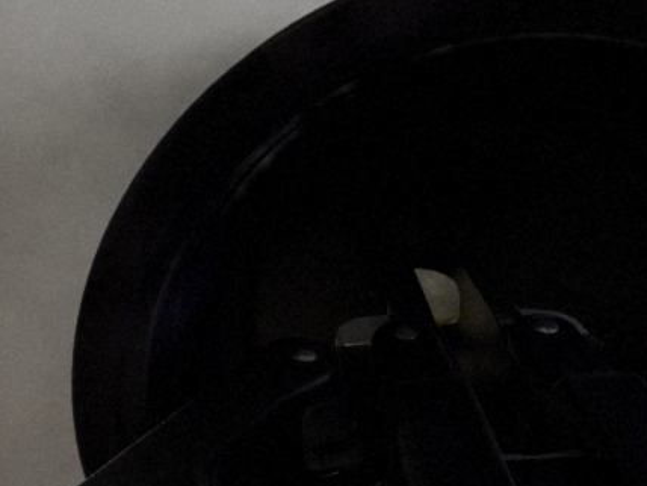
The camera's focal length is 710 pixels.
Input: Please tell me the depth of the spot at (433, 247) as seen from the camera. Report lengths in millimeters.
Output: 184 mm.
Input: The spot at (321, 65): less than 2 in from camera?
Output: No.
